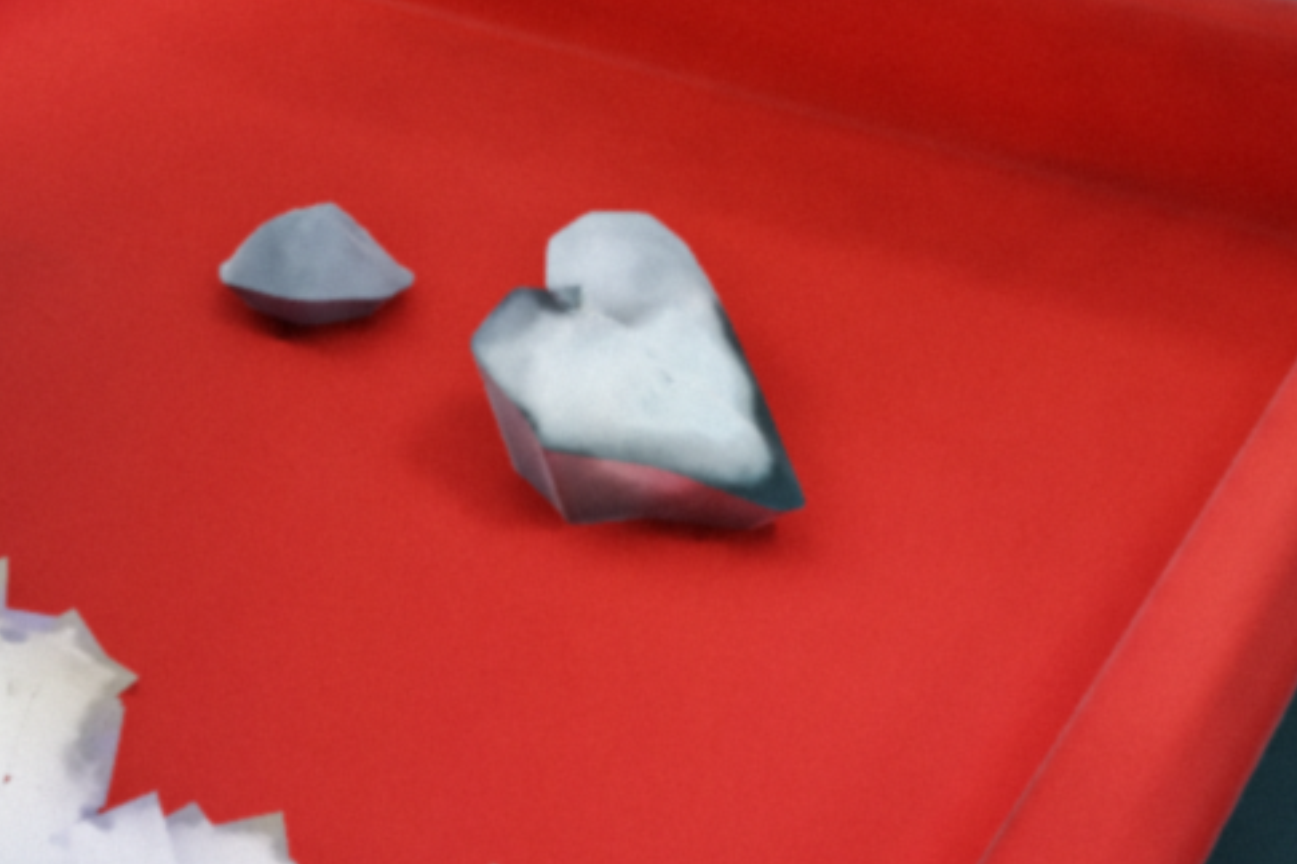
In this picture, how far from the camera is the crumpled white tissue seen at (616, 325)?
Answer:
Roughly 25.3 centimetres.
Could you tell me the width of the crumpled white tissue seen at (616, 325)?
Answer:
Roughly 3.5 centimetres.
